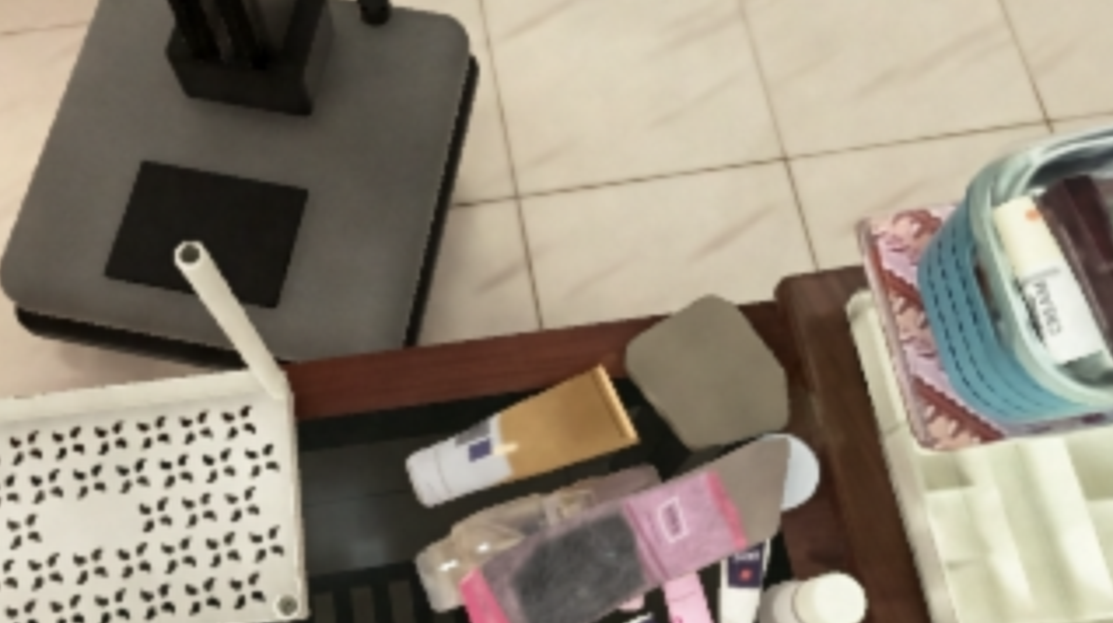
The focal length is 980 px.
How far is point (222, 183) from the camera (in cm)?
111.6
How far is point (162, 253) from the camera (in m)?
1.089
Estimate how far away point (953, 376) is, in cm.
59.2
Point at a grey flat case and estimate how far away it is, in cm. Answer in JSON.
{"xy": [733, 393], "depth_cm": 77.2}
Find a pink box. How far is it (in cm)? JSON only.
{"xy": [904, 225], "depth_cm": 63.9}
